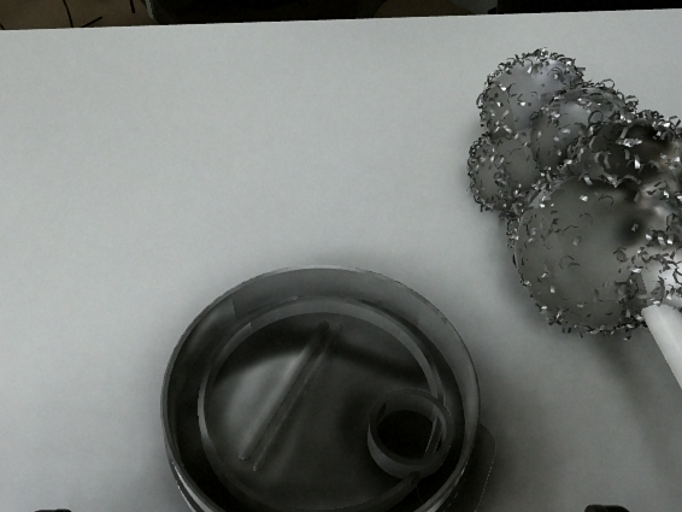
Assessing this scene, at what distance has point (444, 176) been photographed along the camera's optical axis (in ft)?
0.80

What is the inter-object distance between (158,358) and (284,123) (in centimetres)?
12.3

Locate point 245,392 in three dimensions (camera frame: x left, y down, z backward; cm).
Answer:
(2.6, 3.7, -16.9)

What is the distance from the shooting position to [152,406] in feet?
0.57

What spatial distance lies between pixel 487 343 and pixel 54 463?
0.414ft

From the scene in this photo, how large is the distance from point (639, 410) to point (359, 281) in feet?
0.29

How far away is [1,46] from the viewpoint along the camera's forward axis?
0.987ft

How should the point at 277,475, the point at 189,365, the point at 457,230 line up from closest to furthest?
the point at 277,475
the point at 189,365
the point at 457,230

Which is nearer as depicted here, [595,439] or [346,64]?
[595,439]

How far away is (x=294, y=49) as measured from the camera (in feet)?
1.00

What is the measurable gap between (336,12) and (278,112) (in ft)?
5.00

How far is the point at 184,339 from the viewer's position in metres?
0.17

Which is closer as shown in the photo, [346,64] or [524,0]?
[346,64]

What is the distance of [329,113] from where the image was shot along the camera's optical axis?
0.885 ft

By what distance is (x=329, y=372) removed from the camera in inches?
6.83

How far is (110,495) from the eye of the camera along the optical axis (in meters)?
0.16

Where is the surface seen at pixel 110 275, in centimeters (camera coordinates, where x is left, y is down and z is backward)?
(7.6, 0.6, -20.5)

